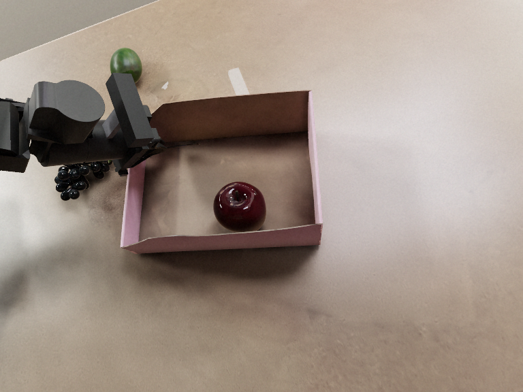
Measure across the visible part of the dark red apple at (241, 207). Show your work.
Actual span ≈ 7.9 cm
Endpoints: (213, 207), (266, 207)
Apparent span = 266 - 213 = 53 px
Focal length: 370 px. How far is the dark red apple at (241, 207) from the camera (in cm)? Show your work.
Depth = focal length · actual span / apparent span = 370 · 7.9 / 53 = 55.2 cm
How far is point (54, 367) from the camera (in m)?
0.572
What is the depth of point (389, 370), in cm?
51.3
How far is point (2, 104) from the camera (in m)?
0.432
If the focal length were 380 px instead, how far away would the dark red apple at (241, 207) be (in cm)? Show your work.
Depth = focal length · actual span / apparent span = 380 · 7.9 / 53 = 56.6 cm
